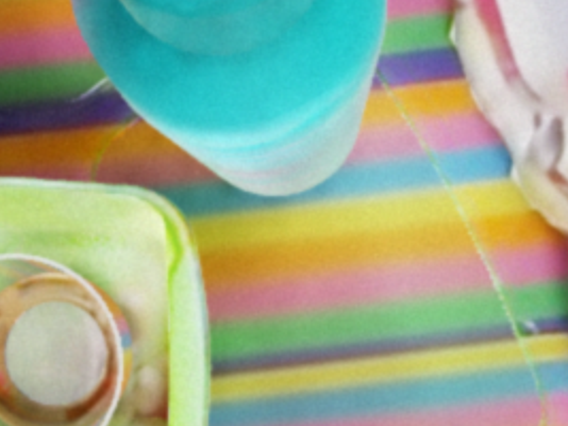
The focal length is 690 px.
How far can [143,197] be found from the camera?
327mm

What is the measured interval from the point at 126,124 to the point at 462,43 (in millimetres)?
198

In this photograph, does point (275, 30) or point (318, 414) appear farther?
point (318, 414)

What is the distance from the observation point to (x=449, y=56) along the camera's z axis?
40.0 cm

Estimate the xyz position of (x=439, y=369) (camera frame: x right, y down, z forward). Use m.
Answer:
(0.088, 0.088, 0.385)

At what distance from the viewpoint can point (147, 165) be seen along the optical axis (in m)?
0.41

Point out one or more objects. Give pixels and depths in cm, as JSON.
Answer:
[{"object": "teal container", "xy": [281, 101], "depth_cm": 19.7}, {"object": "small clear container", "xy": [22, 331], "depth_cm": 39.8}]

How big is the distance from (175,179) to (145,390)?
12.1 cm

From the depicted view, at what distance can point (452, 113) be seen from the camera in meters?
0.40

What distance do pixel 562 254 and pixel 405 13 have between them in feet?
0.54

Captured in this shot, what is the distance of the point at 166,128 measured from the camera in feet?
0.73

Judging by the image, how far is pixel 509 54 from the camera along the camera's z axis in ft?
1.26

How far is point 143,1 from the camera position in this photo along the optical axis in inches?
6.39

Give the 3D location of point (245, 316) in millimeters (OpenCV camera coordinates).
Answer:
(-21, 59, 395)

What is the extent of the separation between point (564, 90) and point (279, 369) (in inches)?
8.66

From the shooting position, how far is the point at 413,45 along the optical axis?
0.40 m
